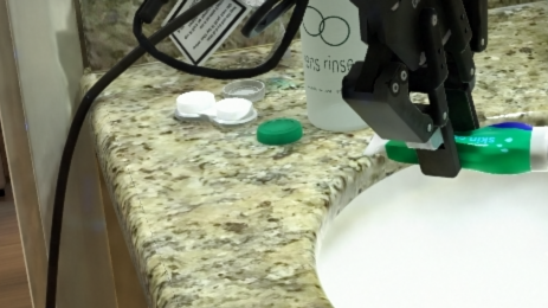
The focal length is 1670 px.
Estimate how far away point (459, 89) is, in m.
0.903
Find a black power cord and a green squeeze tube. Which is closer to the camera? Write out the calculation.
Black power cord: pixel (107, 81), depth ≈ 127.2 cm
Green squeeze tube: pixel (481, 153), depth ≈ 90.4 cm
Compare the depths: 90.4 < 127.2
Closer: green squeeze tube
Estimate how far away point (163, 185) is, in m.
1.131
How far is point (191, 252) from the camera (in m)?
1.034
